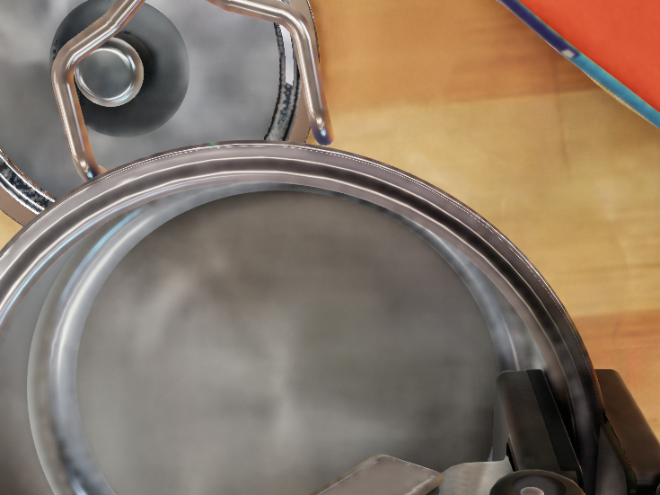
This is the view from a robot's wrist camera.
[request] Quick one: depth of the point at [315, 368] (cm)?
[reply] 17.4
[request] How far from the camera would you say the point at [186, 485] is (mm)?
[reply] 182
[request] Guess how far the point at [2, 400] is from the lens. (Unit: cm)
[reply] 16.1
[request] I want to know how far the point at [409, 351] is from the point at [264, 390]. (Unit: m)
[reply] 0.026
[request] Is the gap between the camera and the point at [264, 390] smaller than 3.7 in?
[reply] No
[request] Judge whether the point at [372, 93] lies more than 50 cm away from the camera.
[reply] No
